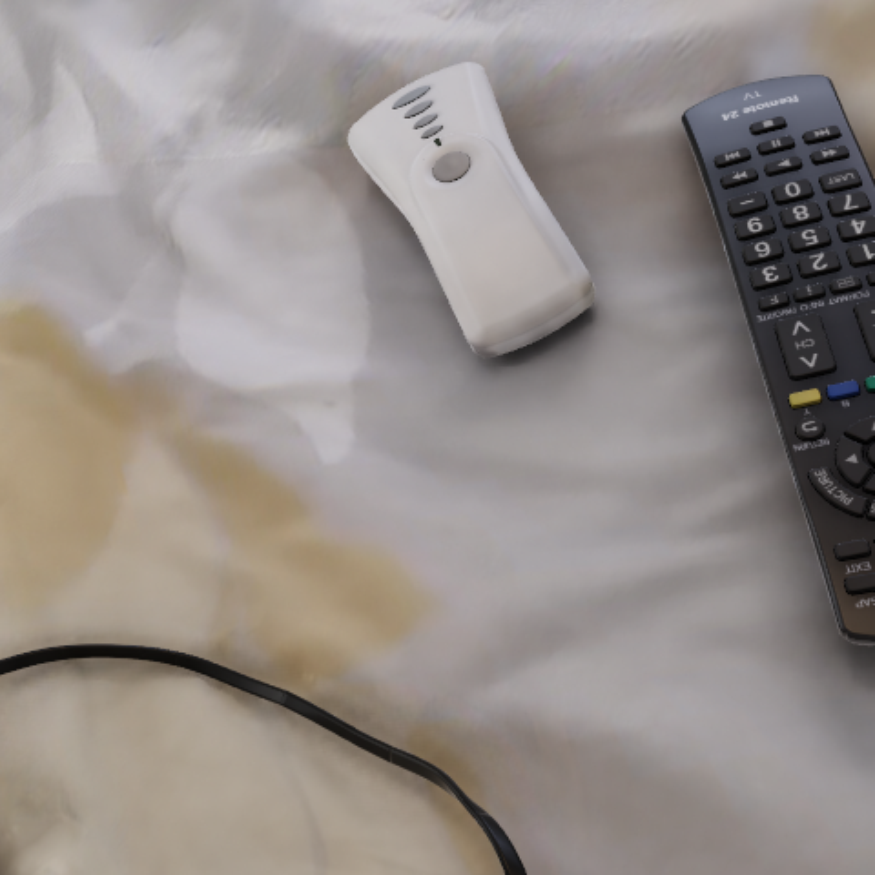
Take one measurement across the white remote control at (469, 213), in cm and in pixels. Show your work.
True size ≈ 4.5 cm
Edge pixels: (419, 239), (532, 182)
Apparent size = √((532 - 419)² + (239 - 182)²) = 127 px
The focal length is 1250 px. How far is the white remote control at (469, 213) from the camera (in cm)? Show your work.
Depth = focal length · true size / apparent size = 1250 · 4.5 / 127 = 44.3 cm
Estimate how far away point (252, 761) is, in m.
0.405
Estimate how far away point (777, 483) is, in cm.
38.2
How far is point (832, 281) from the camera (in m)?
0.379
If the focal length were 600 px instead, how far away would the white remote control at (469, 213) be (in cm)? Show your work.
Depth = focal length · true size / apparent size = 600 · 4.5 / 127 = 21.3 cm
